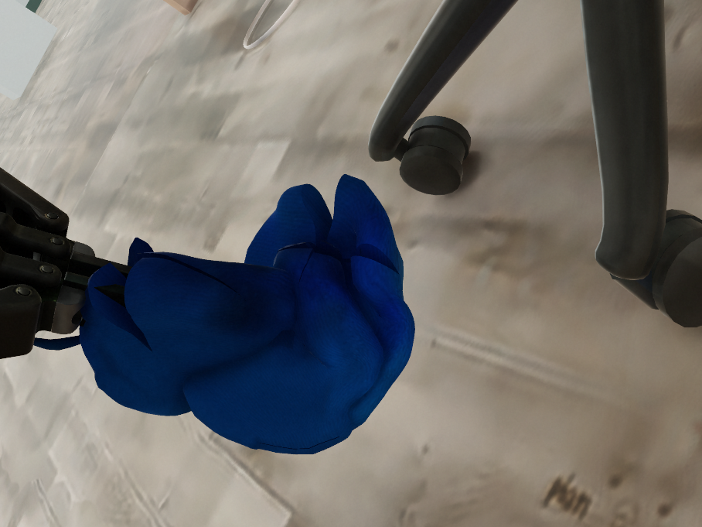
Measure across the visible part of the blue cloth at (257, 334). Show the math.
Physical size ≈ 14.1 cm
Edges: (98, 387), (402, 288)
Size in pixels = sqrt((402 - 98)^2 + (387 - 288)^2) = 320 px
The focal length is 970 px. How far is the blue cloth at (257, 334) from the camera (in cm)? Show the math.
Depth = focal length * physical size / size in pixels = 970 * 14.1 / 320 = 42.7 cm
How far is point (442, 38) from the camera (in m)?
0.794
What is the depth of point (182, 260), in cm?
39.9
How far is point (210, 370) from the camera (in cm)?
43.1
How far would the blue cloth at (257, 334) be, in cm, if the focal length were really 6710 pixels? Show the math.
Depth = focal length * physical size / size in pixels = 6710 * 14.1 / 320 = 295.7 cm
